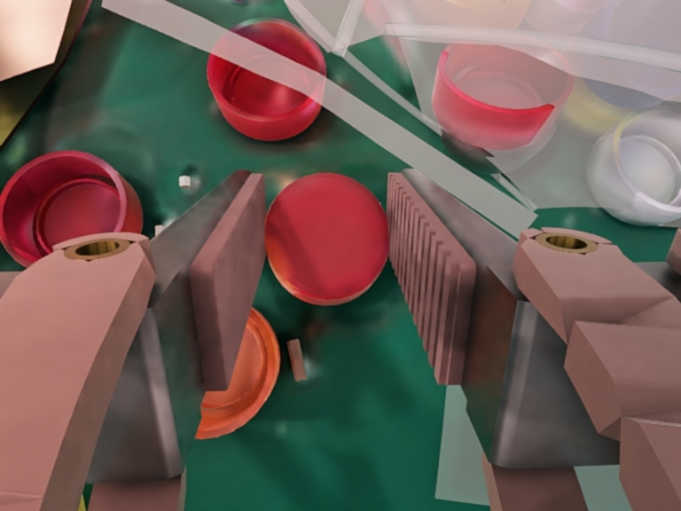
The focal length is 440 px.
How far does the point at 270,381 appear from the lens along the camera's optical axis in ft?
0.33

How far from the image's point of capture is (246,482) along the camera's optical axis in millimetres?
111

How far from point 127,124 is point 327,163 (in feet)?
0.20

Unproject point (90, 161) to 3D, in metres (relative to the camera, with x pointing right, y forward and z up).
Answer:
(-0.065, 0.115, 0.024)

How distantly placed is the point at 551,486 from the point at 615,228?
4.07 inches

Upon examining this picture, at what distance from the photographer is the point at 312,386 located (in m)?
0.12

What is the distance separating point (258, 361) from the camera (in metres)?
0.12

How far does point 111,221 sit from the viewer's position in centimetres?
12.1

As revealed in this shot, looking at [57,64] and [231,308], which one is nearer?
[231,308]

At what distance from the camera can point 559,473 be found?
5.2 cm

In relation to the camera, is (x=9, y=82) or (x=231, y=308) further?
(x=9, y=82)

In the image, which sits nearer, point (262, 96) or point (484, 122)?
point (484, 122)

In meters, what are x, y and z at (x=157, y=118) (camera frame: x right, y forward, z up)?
(-0.054, 0.131, 0.041)

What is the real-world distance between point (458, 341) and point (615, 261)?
2.4 centimetres

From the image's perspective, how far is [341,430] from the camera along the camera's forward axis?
11.5 cm

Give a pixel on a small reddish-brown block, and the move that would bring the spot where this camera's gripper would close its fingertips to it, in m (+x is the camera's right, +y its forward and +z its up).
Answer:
(298, 359), offset (-0.008, 0.005, -0.038)

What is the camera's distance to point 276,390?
11.6 centimetres

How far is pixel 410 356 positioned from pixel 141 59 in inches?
4.69
